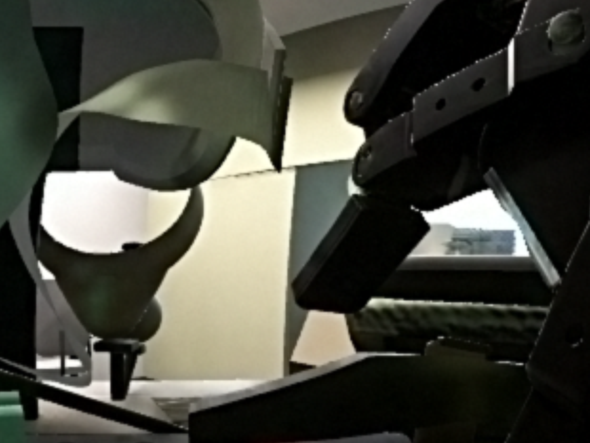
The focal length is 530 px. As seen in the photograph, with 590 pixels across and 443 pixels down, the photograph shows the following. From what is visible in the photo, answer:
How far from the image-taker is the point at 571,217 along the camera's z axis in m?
0.073

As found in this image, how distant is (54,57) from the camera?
20.3cm

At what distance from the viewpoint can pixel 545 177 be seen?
8.0cm

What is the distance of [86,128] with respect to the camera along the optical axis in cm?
24.0

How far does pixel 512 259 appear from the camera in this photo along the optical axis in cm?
24.9

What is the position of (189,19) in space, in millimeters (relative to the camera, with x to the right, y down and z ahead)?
(-51, -92, 230)

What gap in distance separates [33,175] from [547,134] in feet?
0.306

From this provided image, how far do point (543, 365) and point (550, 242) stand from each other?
0.021m

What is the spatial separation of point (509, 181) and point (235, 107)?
7.9cm

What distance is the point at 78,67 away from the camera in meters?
0.209

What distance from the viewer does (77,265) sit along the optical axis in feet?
0.795

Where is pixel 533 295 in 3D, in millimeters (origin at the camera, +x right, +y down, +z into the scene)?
(130, 39, 266)

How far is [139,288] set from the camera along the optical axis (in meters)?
0.258

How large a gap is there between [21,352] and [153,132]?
4.40 inches

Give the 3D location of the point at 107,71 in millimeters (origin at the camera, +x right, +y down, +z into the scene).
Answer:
(-91, -72, 237)

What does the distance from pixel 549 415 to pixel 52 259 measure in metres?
0.239

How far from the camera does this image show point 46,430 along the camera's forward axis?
0.199 meters
